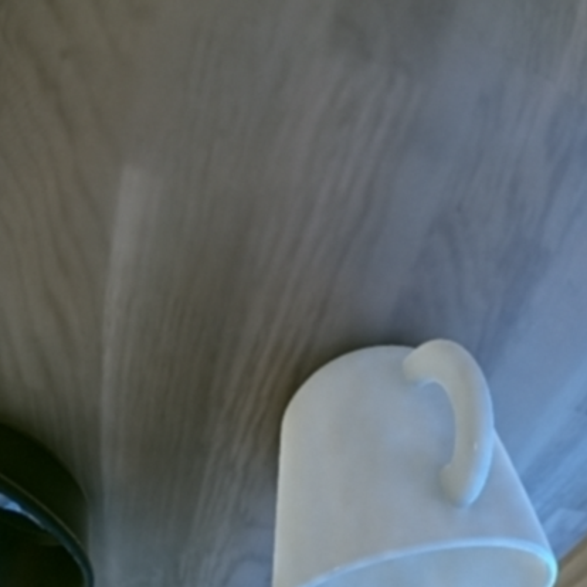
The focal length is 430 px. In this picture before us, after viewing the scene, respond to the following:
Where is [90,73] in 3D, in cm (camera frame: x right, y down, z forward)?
(-6.1, -7.1, 11.3)

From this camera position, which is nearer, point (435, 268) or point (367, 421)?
point (367, 421)

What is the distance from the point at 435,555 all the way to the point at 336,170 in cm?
14.1

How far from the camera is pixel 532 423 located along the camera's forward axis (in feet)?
0.545

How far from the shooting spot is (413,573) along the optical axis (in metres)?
0.134

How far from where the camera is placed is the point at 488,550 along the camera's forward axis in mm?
120

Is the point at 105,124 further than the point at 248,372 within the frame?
No

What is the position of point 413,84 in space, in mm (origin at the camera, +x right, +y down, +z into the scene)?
(34, -63, 115)

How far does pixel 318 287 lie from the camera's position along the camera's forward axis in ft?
0.467

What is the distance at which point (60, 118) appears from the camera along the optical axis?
0.387 feet

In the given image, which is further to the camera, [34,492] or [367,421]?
[34,492]

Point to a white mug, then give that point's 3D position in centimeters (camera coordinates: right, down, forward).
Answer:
(397, 487), at (2.4, 4.3, 8.8)

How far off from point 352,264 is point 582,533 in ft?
0.797

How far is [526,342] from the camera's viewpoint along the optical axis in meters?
0.150

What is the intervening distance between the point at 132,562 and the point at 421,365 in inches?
8.69

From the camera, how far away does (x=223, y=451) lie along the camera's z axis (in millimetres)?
173

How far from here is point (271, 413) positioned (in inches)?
6.46
